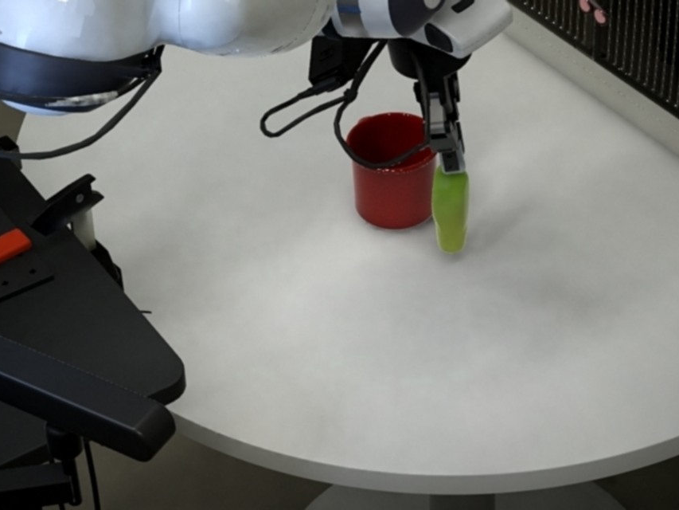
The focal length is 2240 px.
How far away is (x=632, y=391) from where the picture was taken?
6.699ft

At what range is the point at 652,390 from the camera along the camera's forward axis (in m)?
2.041

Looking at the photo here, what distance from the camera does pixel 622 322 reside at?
6.920ft

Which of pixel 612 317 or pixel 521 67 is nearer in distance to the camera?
pixel 612 317

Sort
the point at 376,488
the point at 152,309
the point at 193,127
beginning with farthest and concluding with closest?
the point at 193,127
the point at 152,309
the point at 376,488

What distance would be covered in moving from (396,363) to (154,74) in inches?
24.94

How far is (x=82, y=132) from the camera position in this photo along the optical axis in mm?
2361

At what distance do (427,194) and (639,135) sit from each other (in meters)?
0.257

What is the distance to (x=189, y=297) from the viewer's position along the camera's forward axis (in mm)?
2165

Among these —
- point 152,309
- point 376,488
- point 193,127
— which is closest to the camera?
point 376,488

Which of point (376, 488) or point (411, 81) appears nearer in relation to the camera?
point (376, 488)

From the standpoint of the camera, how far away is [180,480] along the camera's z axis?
2977 millimetres

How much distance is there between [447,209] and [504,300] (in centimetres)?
11.1

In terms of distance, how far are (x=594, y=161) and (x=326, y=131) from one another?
0.281m

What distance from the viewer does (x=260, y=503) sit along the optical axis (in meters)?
2.942

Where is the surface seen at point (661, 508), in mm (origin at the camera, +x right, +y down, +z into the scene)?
(419, 329, 2907)

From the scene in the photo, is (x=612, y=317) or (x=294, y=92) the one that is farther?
(x=294, y=92)

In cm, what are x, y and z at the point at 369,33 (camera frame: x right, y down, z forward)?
(2.5, -18.1, 182.8)

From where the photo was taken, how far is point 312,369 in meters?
2.084

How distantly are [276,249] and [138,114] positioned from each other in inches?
10.62

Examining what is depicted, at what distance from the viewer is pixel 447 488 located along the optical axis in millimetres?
1990

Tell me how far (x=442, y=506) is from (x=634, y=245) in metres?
0.577

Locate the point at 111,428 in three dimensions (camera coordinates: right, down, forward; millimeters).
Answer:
(-145, 110, 1424)
